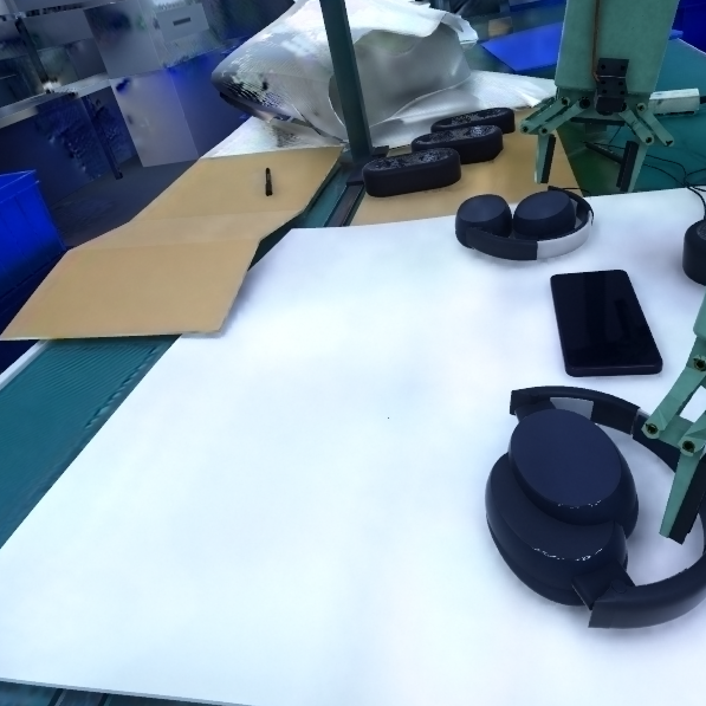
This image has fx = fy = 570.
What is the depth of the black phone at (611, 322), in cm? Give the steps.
Real size ≈ 8.1 cm
Opposite edges: (558, 332), (645, 317)
Size in pixels = √((645 - 558)² + (332 - 317)²) = 88 px
Distance from the camera = focal length · real size / size in pixels = 570 · 8.1 / 88 = 52.5 cm
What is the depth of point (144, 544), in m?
0.434
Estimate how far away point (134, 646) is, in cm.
36.5
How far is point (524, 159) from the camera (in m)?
1.001
